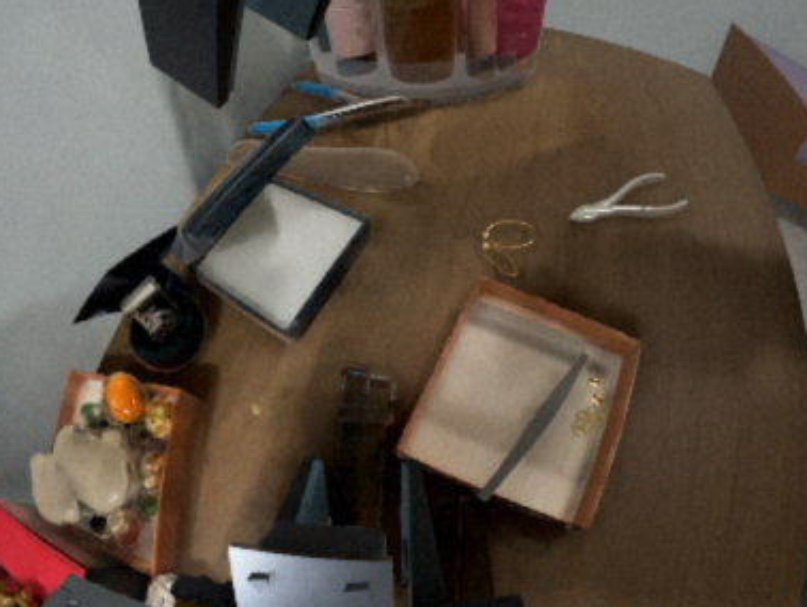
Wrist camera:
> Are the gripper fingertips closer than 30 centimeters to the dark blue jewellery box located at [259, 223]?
yes
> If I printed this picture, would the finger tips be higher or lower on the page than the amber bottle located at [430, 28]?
lower
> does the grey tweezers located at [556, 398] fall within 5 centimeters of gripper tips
no
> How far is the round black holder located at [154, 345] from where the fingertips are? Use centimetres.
14 centimeters
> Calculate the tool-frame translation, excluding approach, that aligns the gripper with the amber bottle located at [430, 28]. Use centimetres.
right by 4 centimeters, up by 24 centimeters
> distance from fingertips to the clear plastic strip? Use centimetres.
19 centimeters
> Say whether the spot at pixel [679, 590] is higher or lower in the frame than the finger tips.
lower
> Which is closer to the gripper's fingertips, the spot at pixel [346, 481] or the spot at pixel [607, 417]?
the spot at pixel [346, 481]
